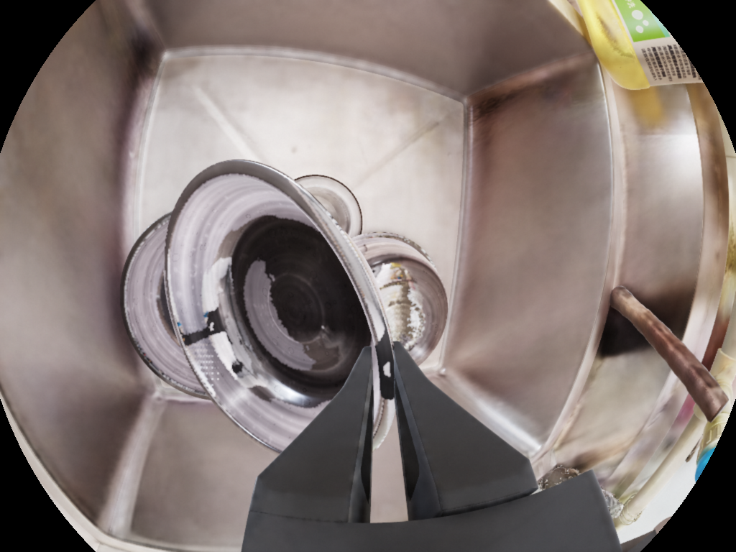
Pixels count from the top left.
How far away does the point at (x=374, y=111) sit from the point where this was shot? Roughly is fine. Roughly 29 centimeters from the viewpoint.
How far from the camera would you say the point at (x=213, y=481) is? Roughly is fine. It's roughly 17 centimeters from the lens.
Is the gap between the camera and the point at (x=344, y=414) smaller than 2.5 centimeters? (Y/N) N
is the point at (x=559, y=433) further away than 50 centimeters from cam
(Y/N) N
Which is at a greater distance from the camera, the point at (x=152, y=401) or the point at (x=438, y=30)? The point at (x=152, y=401), by depth.
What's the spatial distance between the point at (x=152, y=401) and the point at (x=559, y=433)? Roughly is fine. Approximately 52 centimeters.
